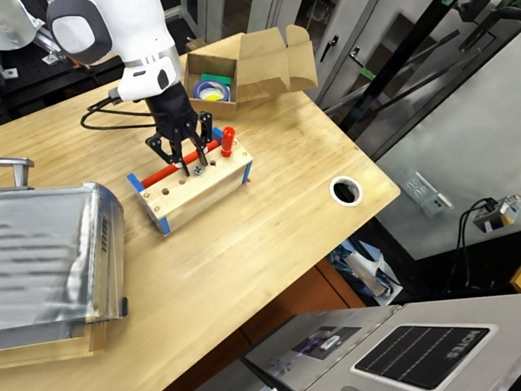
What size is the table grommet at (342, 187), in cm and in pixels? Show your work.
True size ≈ 9.3 cm
Edge pixels: (333, 178), (358, 203)
Size in pixels = √((358 − 333)² + (203 − 178)²) = 35 px
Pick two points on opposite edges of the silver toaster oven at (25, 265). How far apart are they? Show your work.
True size ≈ 27.3 cm
Edge pixels: (20, 157), (29, 345)
Size in pixels = √((29 − 20)² + (345 − 157)²) = 188 px
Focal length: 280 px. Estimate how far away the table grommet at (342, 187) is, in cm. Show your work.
Distance = focal length × true size ÷ size in pixels = 280 × 9.3 ÷ 35 = 74.4 cm
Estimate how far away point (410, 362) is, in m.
0.36
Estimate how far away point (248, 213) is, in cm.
70.0
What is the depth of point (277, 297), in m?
1.26
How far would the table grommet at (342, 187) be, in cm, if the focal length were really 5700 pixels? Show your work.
Distance = focal length × true size ÷ size in pixels = 5700 × 9.3 ÷ 35 = 1514.6 cm
